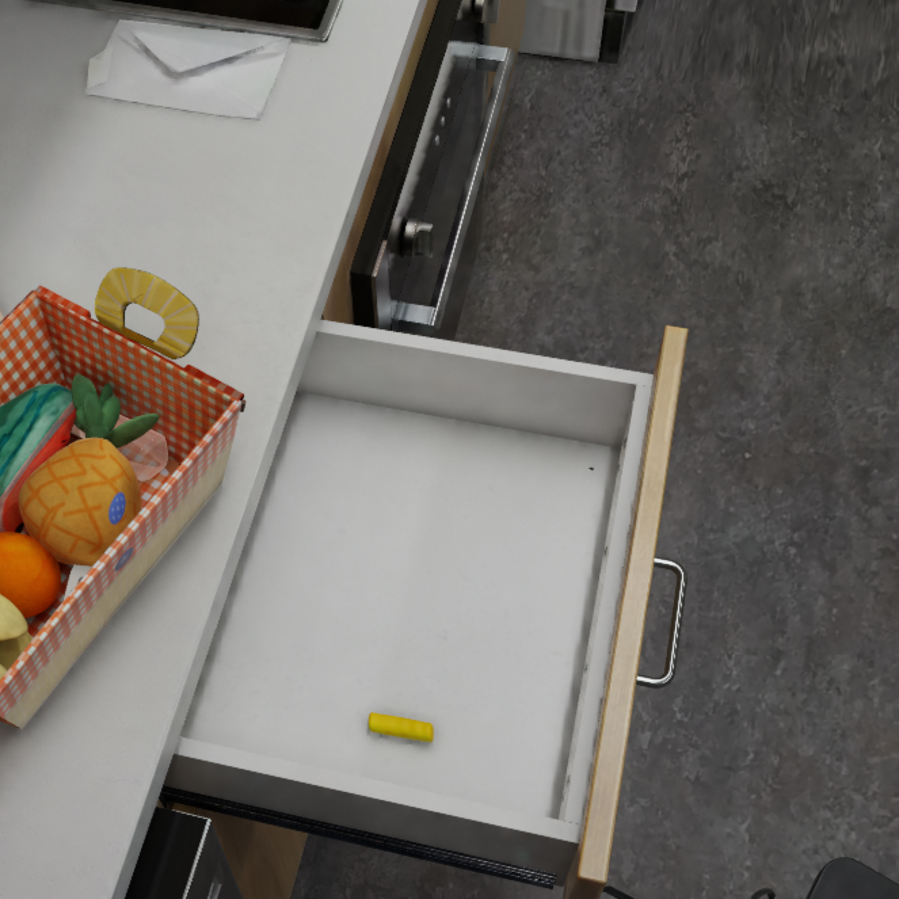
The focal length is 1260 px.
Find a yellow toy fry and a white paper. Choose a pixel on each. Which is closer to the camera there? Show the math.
Yellow toy fry: pixel (396, 726), depth ~ 96.2 cm
White paper: pixel (239, 83), depth ~ 110.7 cm
Depths: 96.2 < 110.7
Closer: yellow toy fry
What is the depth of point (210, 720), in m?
0.982
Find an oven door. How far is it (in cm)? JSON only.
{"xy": [429, 286], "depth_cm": 151.5}
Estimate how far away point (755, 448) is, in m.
1.936
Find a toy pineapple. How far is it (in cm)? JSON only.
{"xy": [95, 486], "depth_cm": 80.4}
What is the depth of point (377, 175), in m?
1.227
